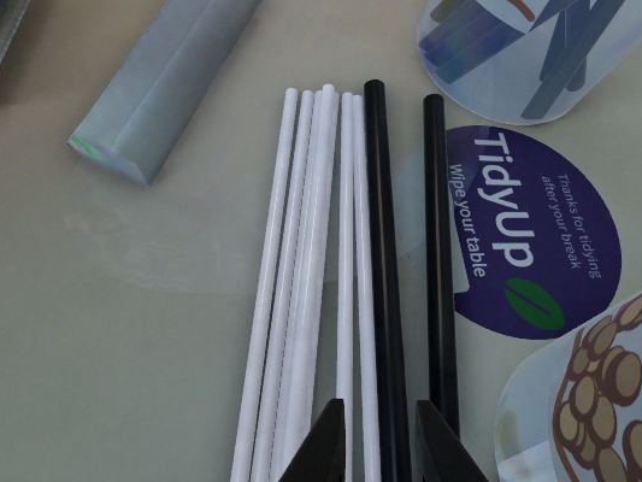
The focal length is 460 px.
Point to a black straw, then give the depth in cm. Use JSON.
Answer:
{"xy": [443, 272], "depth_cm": 19.4}

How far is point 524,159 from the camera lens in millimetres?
244

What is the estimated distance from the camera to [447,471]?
0.236 feet

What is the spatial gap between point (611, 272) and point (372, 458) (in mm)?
149

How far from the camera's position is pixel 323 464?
0.075 meters

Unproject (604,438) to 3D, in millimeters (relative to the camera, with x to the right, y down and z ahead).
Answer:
(70, 49, 111)

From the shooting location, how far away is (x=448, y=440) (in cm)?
8.1

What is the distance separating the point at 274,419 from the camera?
166mm

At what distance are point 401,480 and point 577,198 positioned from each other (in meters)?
0.170

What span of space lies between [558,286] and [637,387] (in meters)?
0.117

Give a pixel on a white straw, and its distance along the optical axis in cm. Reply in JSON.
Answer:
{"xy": [295, 389], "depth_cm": 16.5}

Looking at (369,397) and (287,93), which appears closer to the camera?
(369,397)

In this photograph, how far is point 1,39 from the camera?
20.9 centimetres

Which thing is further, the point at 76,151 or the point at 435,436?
the point at 76,151

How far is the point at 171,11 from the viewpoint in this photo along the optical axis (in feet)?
0.744

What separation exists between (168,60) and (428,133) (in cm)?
12.7

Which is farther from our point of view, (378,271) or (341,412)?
(378,271)

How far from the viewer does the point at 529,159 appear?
245 millimetres

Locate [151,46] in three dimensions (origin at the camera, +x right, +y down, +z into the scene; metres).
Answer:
(-0.077, -0.089, 0.215)
